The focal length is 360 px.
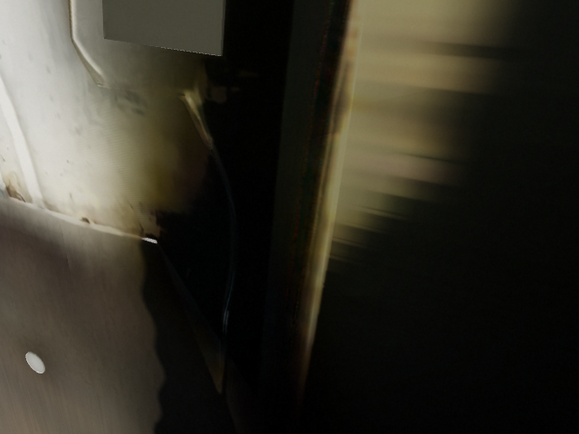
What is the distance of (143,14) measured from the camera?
30.2 centimetres

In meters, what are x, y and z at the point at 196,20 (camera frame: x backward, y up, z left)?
(-0.287, 0.158, 0.074)

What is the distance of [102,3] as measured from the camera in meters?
0.31

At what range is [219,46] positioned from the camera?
290 millimetres

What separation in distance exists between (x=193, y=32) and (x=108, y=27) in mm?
89

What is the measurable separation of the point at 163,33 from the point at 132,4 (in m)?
0.04

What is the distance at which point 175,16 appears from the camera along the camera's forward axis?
29.3 cm

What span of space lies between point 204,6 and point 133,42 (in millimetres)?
82

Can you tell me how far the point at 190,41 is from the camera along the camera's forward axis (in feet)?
0.97

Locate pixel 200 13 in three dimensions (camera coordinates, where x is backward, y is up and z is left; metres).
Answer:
(-0.284, 0.161, 0.070)

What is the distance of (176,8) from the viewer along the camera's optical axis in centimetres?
28.9

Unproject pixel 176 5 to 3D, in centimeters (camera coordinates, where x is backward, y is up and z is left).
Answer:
(-28.8, 17.0, 9.0)

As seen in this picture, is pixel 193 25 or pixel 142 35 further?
pixel 142 35

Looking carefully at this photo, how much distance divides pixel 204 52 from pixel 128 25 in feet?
0.25

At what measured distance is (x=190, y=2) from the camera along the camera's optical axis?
0.928 ft

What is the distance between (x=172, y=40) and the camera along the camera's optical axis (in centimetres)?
30.3

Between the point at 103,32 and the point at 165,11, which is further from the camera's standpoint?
the point at 103,32

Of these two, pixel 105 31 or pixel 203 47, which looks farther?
pixel 105 31

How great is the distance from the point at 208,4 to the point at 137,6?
0.230ft

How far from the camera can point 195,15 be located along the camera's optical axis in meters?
0.29
